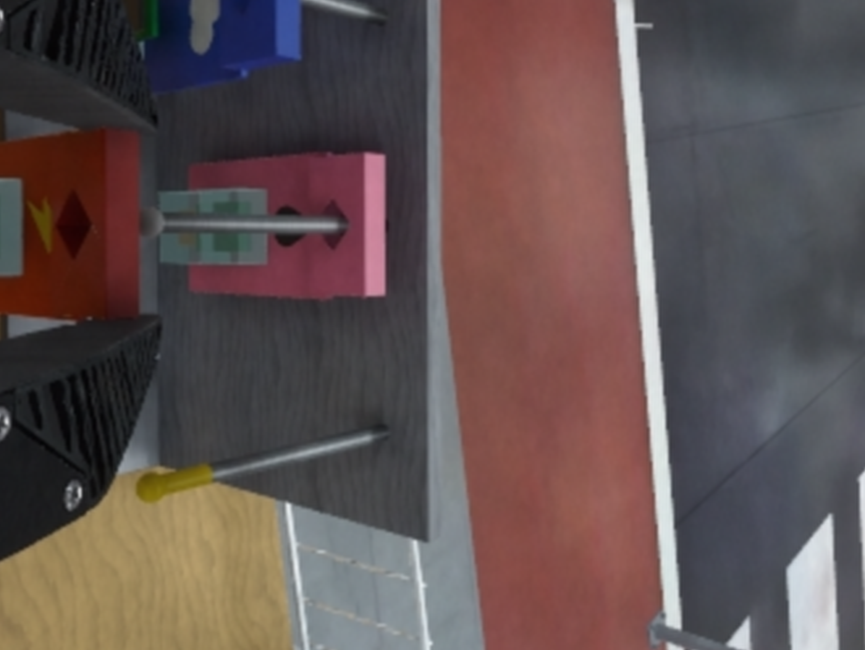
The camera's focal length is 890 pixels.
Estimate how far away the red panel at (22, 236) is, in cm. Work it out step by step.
Actual size ≈ 4.4 cm
Edge pixels: (22, 139), (22, 317)
Apparent size = 317 - 139 = 178 px
Depth = focal length * actual size / apparent size = 890 * 4.4 / 178 = 22.0 cm
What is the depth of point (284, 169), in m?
0.278
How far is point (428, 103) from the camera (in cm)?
25.6
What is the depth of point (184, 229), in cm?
21.3
